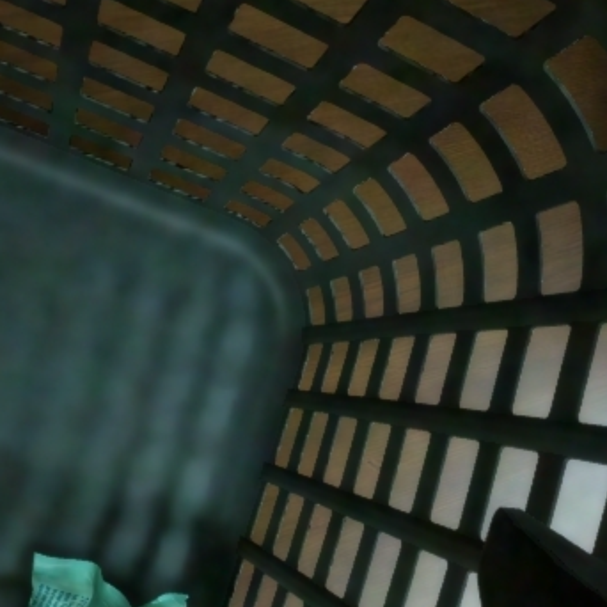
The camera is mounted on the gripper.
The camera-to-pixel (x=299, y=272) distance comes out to 32.7cm.
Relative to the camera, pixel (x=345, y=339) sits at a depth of 29.6cm.
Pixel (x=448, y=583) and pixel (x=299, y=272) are 16.6cm apart.
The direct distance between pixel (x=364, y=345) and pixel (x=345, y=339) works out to 9.6cm.
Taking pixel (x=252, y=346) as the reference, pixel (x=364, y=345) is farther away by 5.3cm.
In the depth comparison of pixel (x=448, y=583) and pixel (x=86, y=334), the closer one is pixel (x=448, y=583).
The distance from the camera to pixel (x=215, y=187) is 29.7cm.
